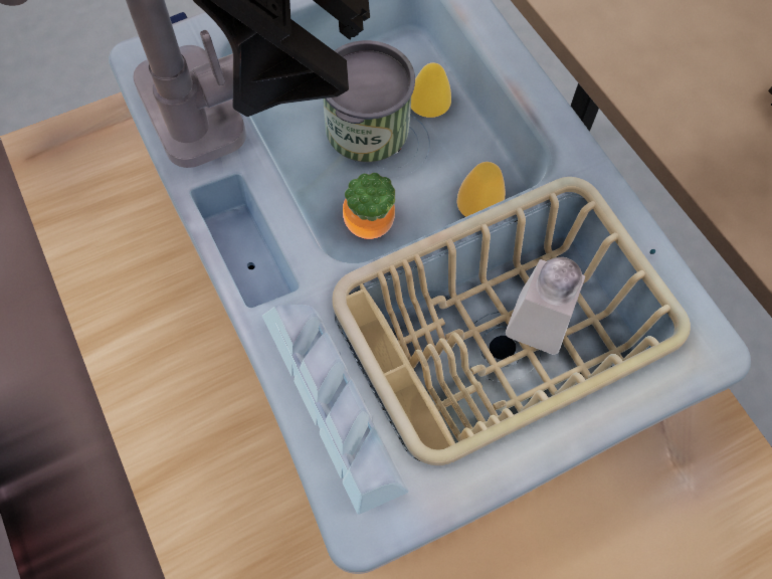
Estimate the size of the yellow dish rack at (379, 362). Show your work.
Physical span ≈ 18.4 cm
Edges: (372, 382), (639, 248)
Span in the image = sqrt((639 - 372)^2 + (382 - 248)^2) = 299 px
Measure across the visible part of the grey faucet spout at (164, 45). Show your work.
Physical span ≈ 1.9 cm
Edges: (144, 52), (176, 41)
Span in the image = sqrt((176 - 144)^2 + (52 - 41)^2) = 34 px
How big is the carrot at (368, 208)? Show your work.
Physical span ≈ 4.5 cm
Edges: (368, 174), (368, 238)
Span in the image = 238 - 174 = 64 px
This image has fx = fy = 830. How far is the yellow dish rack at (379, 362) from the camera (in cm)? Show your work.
Distance from the camera = focal length * physical span / span in the image = 830 * 18.4 / 299 = 51.1 cm
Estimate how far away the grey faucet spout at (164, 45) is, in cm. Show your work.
Distance from the camera = focal length * physical span / span in the image = 830 * 1.9 / 34 = 46.4 cm
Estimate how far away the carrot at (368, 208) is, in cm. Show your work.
Distance from the camera = focal length * physical span / span in the image = 830 * 4.5 / 64 = 58.4 cm
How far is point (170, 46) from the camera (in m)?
0.461
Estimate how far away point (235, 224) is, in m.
0.562
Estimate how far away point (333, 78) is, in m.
0.432
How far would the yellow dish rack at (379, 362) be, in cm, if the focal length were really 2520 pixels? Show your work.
Distance from the camera = focal length * physical span / span in the image = 2520 * 18.4 / 299 = 155.1 cm
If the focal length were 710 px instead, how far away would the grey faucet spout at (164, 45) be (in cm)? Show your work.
Distance from the camera = focal length * physical span / span in the image = 710 * 1.9 / 34 = 39.7 cm
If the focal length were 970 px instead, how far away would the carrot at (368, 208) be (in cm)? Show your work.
Distance from the camera = focal length * physical span / span in the image = 970 * 4.5 / 64 = 68.2 cm
